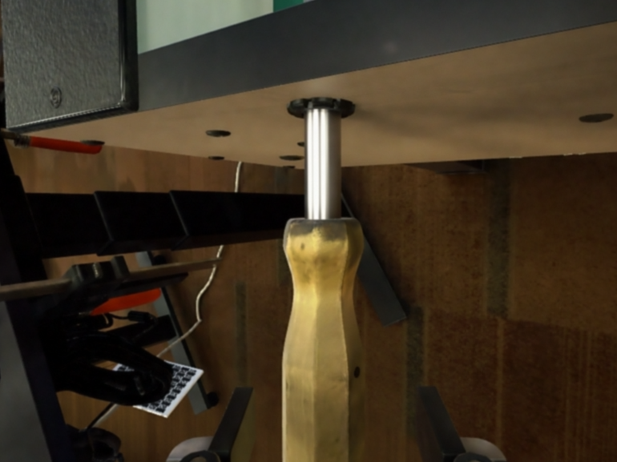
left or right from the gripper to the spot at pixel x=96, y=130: left
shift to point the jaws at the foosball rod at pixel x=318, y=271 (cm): left: 0.7 and up: 5.1
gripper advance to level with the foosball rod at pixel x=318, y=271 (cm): 1.0
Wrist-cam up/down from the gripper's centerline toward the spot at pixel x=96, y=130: up
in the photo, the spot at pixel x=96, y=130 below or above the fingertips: above
